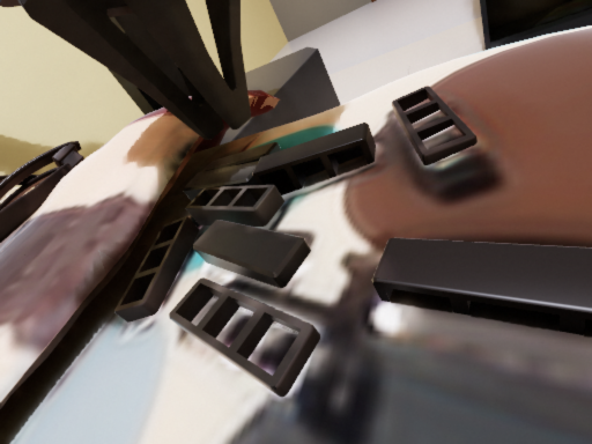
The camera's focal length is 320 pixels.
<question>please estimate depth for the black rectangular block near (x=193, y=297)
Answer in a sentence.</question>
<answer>From where the picture was taken, the black rectangular block near (x=193, y=297) is about 9.0 cm away.</answer>
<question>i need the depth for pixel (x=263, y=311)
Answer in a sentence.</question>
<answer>Pixel (x=263, y=311) sits 7.2 cm from the camera.</answer>
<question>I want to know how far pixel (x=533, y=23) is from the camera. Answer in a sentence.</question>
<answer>From the viewpoint of this photo, pixel (x=533, y=23) is 90.5 cm away.</answer>
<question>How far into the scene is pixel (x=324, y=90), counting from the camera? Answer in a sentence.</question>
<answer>The camera sees pixel (x=324, y=90) at a depth of 81.7 cm.</answer>
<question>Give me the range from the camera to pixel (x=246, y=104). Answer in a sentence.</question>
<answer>From the lens, pixel (x=246, y=104) is about 14.8 cm away.</answer>
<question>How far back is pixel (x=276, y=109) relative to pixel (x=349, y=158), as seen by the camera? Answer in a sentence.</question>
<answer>Relative to the camera, pixel (x=276, y=109) is deeper than pixel (x=349, y=158) by 55.8 cm.</answer>
